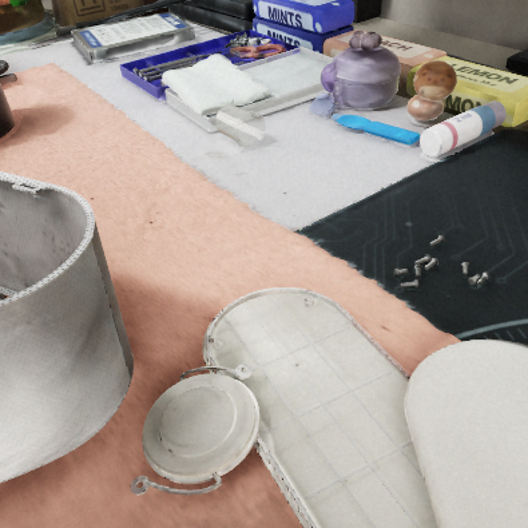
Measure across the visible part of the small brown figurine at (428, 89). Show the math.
True span ≈ 2.0 cm
Edge pixels: (414, 85), (447, 96)
Apparent span = √((447 - 414)² + (96 - 85)²) = 35 px
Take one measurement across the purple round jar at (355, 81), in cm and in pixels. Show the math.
True span ≈ 4.2 cm
Edge pixels: (332, 61), (382, 105)
Apparent span = √((382 - 332)² + (105 - 61)²) = 67 px
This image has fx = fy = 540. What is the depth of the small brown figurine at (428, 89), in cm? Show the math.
Distance = focal length · true span / apparent span = 540 · 2.0 / 35 = 30.9 cm
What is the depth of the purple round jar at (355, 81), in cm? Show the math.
Distance = focal length · true span / apparent span = 540 · 4.2 / 67 = 33.9 cm
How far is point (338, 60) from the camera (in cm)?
33.8
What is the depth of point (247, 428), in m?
0.16
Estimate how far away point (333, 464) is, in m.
0.15
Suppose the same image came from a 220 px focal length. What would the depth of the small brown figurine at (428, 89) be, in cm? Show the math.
Distance = focal length · true span / apparent span = 220 · 2.0 / 35 = 12.6 cm
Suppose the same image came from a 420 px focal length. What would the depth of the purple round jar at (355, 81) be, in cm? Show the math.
Distance = focal length · true span / apparent span = 420 · 4.2 / 67 = 26.3 cm
